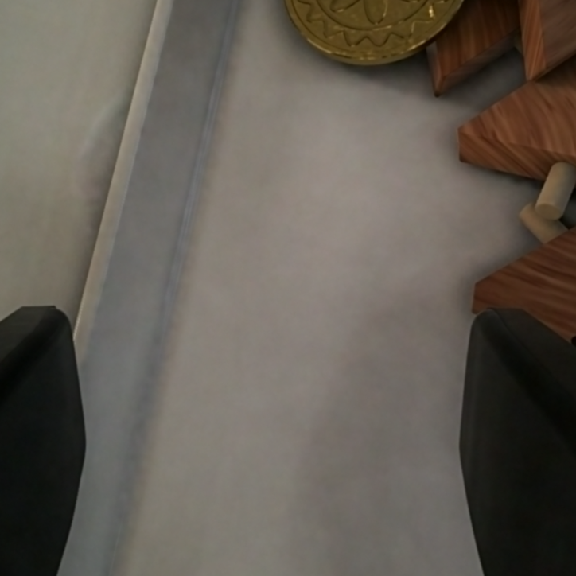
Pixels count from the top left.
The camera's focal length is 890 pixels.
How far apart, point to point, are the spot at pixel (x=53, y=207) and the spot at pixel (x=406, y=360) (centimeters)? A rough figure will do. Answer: 8
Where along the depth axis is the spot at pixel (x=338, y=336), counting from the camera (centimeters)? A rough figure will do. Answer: 17
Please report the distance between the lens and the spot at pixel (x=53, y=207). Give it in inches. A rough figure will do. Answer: 7
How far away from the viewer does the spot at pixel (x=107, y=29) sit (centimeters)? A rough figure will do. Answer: 19
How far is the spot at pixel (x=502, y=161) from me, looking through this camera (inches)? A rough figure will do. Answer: 7
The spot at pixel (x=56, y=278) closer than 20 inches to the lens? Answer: yes
